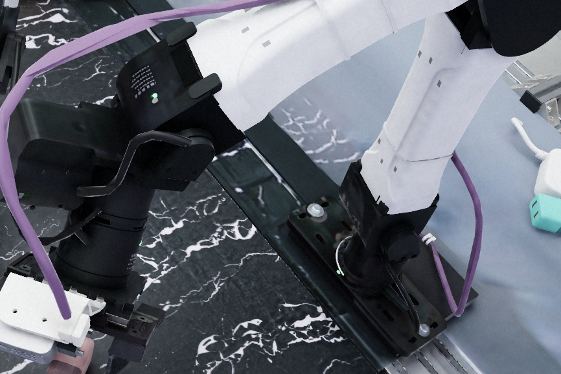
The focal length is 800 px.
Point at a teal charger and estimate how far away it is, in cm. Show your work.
Pixel: (543, 208)
Opposite edges: (550, 231), (559, 198)
Span in pixels = √((559 - 550)² + (231 - 198)²) = 34 px
Real span ≈ 4.5 cm
Distance = focal length · real span / span in pixels = 800 · 4.5 / 34 = 105.9 cm
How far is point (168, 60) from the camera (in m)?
0.527
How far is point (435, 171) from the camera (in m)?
0.696
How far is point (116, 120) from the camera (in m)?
0.556
